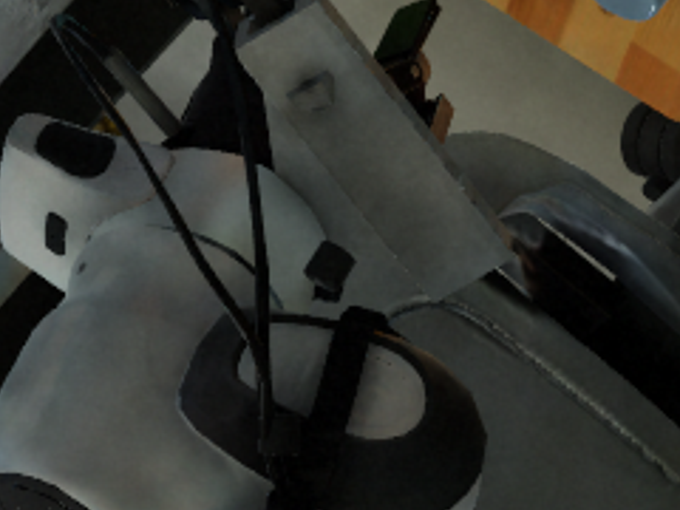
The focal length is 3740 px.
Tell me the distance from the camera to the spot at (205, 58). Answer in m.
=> about 3.24 m
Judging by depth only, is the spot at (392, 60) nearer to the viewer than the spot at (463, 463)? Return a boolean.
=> false
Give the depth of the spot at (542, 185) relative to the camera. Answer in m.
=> about 2.16 m
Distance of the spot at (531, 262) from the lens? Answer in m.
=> about 2.25 m
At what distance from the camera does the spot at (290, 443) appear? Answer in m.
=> about 1.30 m
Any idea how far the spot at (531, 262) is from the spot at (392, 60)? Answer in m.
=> about 0.70 m
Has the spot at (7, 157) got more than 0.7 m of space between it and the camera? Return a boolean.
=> true
